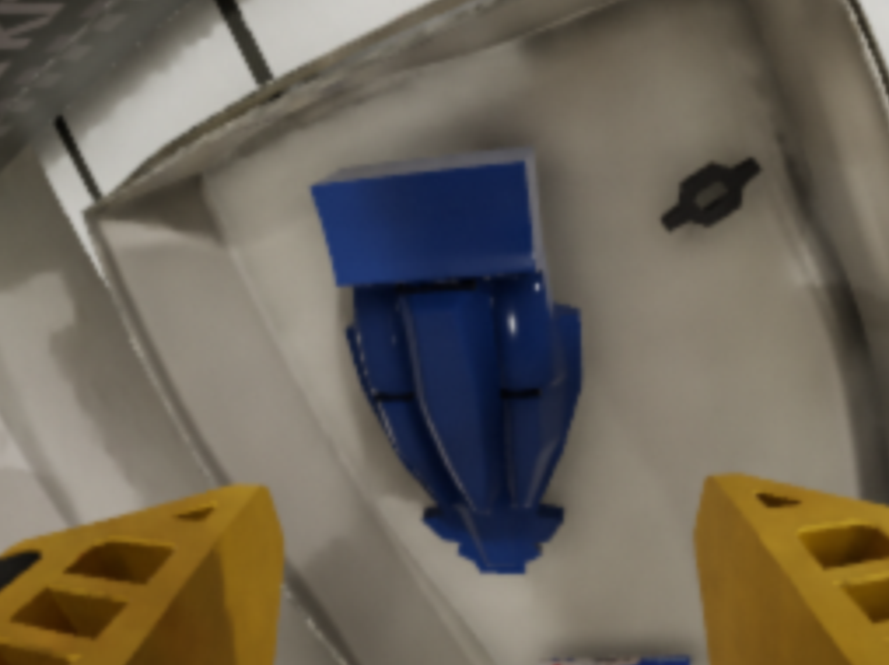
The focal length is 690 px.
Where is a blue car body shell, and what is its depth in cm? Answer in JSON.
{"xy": [484, 453], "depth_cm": 15.2}
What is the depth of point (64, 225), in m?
0.220
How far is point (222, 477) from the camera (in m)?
0.144
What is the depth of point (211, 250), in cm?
15.8
